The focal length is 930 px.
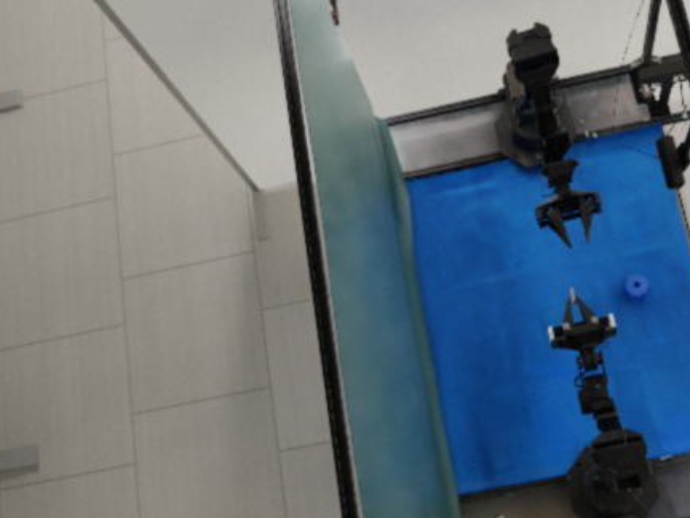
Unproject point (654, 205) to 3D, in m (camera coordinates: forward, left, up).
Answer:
(2.349, -0.793, 0.138)

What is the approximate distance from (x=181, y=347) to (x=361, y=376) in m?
1.921

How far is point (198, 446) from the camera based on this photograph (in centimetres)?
319.3

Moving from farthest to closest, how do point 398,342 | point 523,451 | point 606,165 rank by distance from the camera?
point 606,165
point 523,451
point 398,342

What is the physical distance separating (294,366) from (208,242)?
0.578 metres

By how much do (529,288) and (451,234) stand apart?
0.836 ft

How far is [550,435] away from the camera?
2.229m

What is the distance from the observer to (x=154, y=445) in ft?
10.601

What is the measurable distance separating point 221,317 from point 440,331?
1.167m

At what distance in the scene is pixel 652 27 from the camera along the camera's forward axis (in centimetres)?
228.6

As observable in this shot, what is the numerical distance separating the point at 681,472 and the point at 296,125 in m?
1.299

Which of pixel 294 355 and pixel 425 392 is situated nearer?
pixel 425 392

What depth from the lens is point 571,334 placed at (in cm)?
197.4

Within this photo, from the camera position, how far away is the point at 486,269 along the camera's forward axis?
7.861 feet

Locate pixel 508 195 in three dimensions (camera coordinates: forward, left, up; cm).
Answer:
(244.5, -43.2, 16.7)

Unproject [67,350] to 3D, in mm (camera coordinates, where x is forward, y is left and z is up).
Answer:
(3414, 986, -330)

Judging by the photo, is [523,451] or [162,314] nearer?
[523,451]

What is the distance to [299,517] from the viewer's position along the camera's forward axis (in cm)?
304.2

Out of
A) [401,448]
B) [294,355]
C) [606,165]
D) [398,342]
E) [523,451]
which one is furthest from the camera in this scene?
[294,355]

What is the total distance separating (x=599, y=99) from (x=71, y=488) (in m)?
2.165

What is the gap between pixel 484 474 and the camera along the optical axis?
2236 millimetres

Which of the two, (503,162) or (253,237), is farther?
(253,237)

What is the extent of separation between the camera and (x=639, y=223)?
234.3 centimetres
